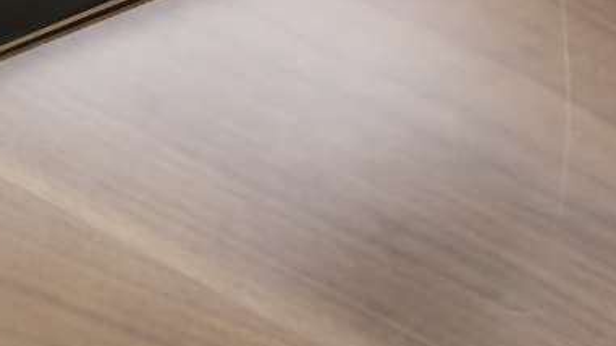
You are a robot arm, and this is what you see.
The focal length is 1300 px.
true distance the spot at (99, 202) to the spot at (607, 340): 6 inches
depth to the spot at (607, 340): 15 inches
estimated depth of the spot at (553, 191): 15 inches
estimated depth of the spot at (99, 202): 15 inches
